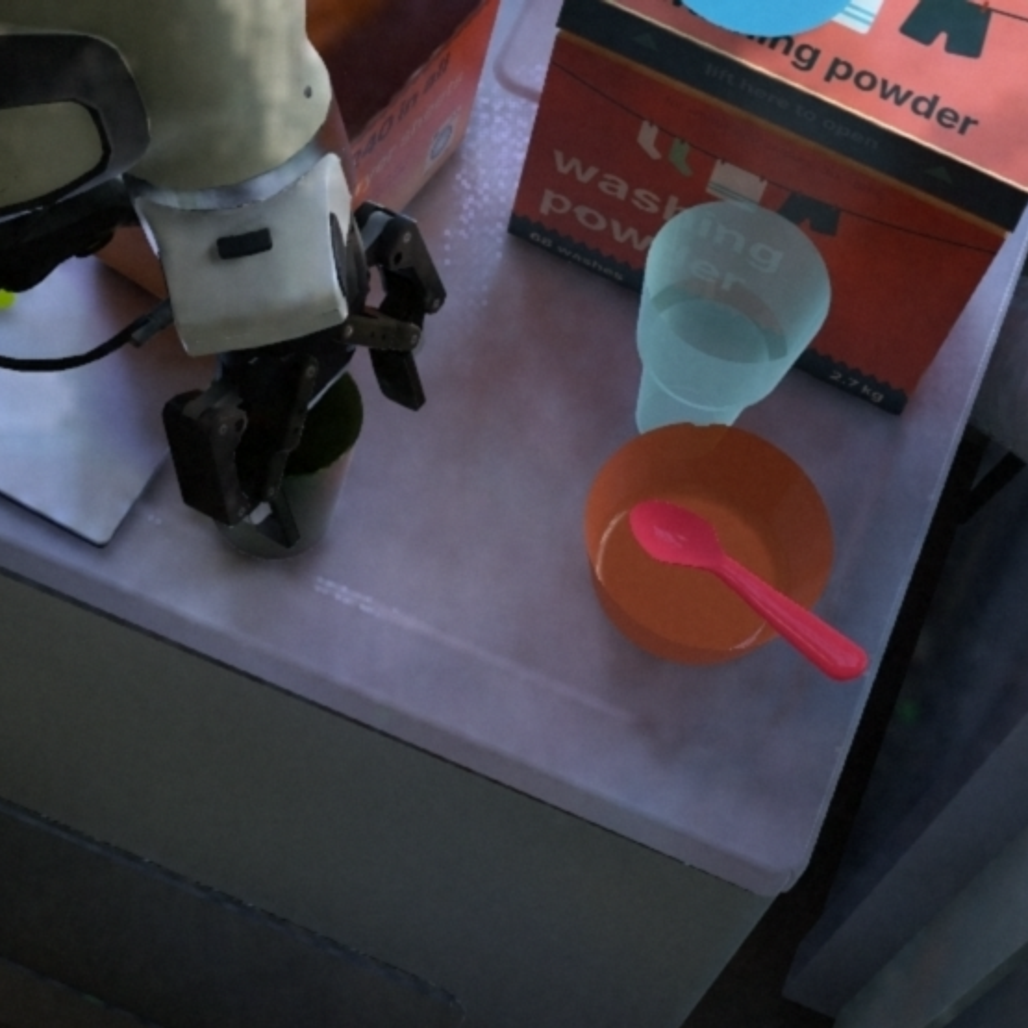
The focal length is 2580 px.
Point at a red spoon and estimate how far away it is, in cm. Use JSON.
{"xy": [665, 538], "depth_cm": 125.6}
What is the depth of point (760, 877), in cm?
119.8
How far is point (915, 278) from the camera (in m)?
1.209
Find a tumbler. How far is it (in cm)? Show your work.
Position in the image: (725, 321)
Edge pixels: (639, 315), (823, 319)
Apparent size = sqrt((823 - 639)**2 + (319 - 315)**2) = 184 px
Real size ~ 8.6 cm
Distance from the camera = focal length * real size / apparent size = 2580 * 8.6 / 184 = 120.6 cm
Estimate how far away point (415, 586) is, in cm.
123.3
